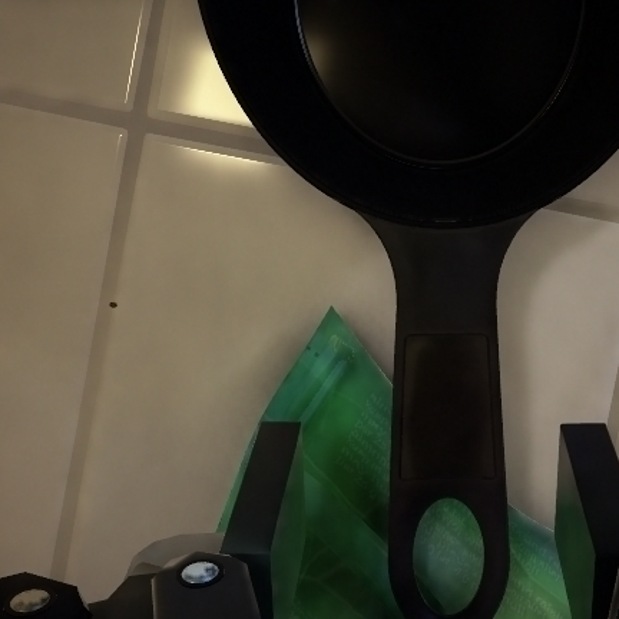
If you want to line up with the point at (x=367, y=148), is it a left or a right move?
Left
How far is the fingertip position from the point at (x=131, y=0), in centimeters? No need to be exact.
12 cm
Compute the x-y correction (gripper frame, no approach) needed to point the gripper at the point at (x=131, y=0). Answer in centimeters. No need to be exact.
Left by 6 cm, then up by 7 cm
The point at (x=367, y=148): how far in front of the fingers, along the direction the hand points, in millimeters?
69 mm
